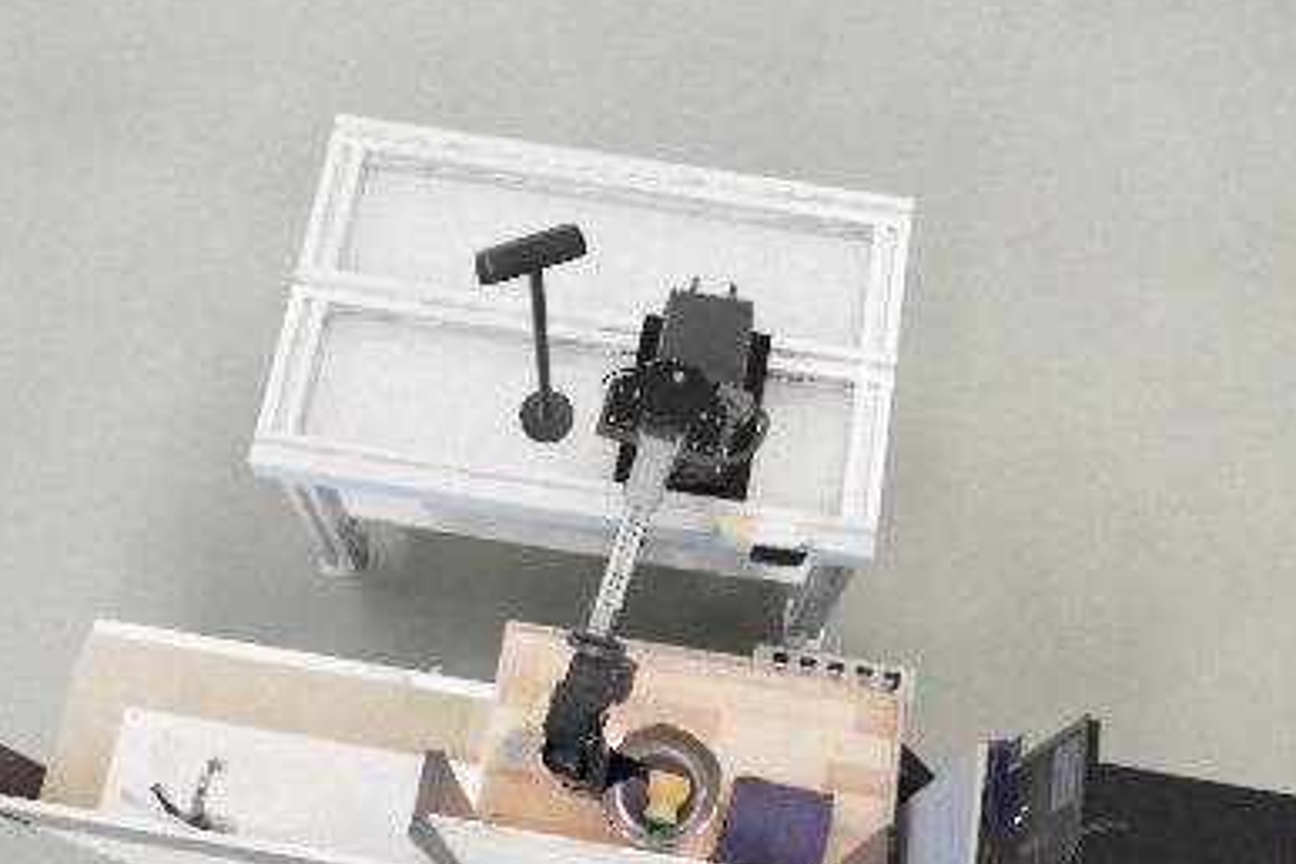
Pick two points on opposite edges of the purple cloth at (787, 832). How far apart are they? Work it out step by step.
Real size ≈ 10.0 cm
Endpoints: (725, 817), (827, 842)
Apparent size = sqrt((827 - 725)^2 + (842 - 817)^2) = 105 px
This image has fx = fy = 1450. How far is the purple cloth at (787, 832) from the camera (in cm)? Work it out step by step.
Distance = focal length * real size / apparent size = 1450 * 10.0 / 105 = 138.1 cm
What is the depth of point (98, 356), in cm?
211.0
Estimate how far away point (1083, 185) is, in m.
2.235
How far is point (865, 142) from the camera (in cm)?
225.0
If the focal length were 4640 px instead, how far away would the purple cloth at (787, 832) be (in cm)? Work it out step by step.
Distance = focal length * real size / apparent size = 4640 * 10.0 / 105 = 441.9 cm
